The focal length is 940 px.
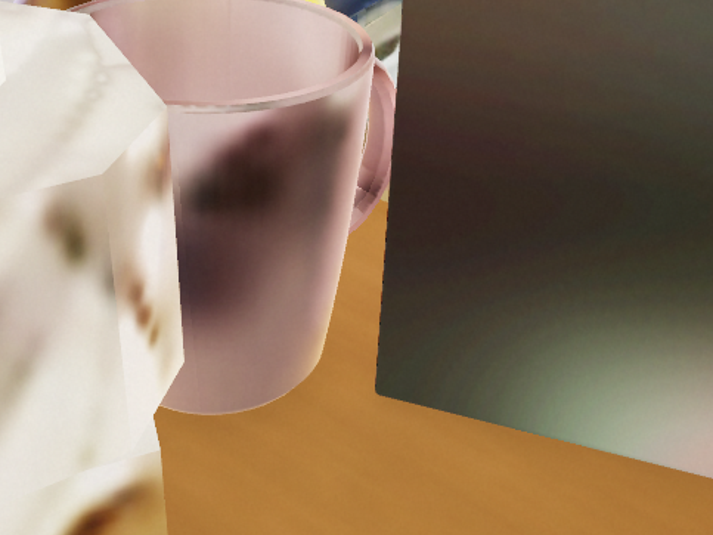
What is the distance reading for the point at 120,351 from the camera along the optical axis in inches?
6.09

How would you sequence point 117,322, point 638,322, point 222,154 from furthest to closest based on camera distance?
point 638,322, point 222,154, point 117,322

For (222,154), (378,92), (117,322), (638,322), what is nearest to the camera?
(117,322)

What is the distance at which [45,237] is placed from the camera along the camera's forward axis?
137 mm

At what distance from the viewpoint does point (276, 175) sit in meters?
0.216

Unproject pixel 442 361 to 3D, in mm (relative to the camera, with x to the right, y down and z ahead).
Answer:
(24, 26, 260)

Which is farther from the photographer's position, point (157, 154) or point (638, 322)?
point (638, 322)

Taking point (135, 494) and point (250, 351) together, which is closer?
point (135, 494)

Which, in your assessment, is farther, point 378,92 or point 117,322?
point 378,92

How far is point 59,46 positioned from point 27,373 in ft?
0.218

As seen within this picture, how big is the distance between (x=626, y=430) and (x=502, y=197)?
2.98 inches

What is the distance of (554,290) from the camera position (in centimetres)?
23.7

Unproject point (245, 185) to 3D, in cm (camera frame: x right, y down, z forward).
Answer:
(-2.5, -1.9, 21.4)

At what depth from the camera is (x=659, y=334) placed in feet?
0.767

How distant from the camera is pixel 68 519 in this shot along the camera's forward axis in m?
0.167

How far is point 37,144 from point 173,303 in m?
0.043

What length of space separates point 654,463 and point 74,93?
18.0 centimetres

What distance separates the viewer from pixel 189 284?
230 millimetres

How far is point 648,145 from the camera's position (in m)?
0.209

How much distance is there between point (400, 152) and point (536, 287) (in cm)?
4.9

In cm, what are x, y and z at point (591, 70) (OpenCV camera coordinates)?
(5.2, -4.4, 20.5)

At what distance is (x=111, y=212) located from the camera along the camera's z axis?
143 millimetres
